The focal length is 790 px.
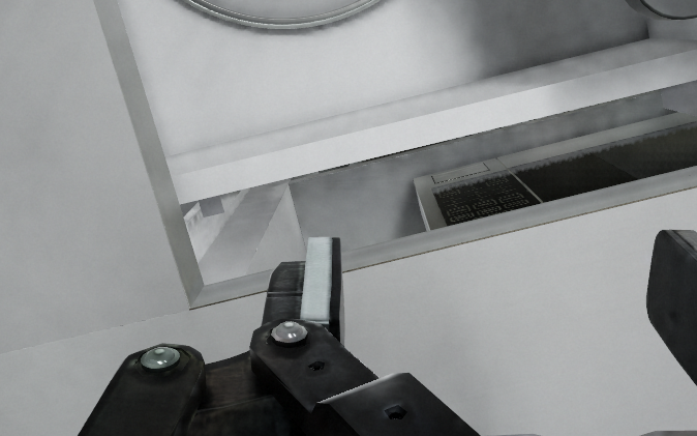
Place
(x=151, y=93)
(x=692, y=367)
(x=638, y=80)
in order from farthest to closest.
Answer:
(x=151, y=93) > (x=638, y=80) > (x=692, y=367)

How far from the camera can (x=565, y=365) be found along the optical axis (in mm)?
380

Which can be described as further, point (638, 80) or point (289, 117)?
point (289, 117)

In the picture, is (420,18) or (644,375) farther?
(420,18)

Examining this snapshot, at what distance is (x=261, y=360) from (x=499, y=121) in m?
0.33

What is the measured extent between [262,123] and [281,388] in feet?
1.48

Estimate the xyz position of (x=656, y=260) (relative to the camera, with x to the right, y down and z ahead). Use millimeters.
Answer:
(64, 9, 162)

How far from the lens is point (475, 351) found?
37.9 cm

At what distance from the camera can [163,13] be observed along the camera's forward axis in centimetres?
53.1

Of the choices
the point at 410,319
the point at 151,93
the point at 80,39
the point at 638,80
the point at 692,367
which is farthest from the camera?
the point at 151,93

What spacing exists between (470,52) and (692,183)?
0.21 metres

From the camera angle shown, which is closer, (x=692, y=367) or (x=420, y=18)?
(x=692, y=367)

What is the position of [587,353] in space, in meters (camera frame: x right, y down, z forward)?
(0.116, 0.066, 0.378)

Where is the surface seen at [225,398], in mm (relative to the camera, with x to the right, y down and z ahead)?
(-18, 26, 114)

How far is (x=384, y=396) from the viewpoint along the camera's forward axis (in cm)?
9.6

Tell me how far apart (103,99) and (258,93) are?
0.644 feet

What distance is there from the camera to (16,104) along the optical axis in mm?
355

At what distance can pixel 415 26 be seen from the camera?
52.9cm

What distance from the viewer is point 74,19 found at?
346mm

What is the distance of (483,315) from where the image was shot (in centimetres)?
37.5

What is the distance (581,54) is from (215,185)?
268 mm

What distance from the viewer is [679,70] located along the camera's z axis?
41.6 centimetres

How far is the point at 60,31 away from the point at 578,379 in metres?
0.29
